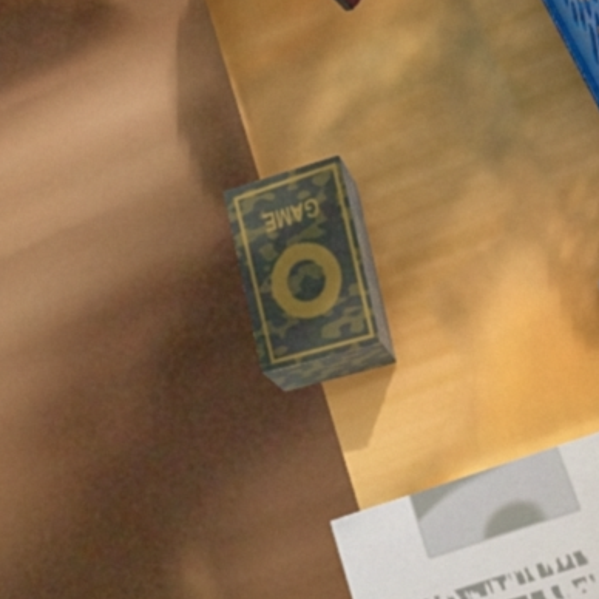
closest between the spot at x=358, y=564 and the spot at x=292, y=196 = the spot at x=358, y=564
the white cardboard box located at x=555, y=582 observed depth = 53.4 cm
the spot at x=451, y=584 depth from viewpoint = 54.4 cm
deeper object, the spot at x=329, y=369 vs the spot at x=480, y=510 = the spot at x=329, y=369
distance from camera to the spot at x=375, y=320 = 61.6 cm
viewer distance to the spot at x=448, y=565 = 54.7 cm
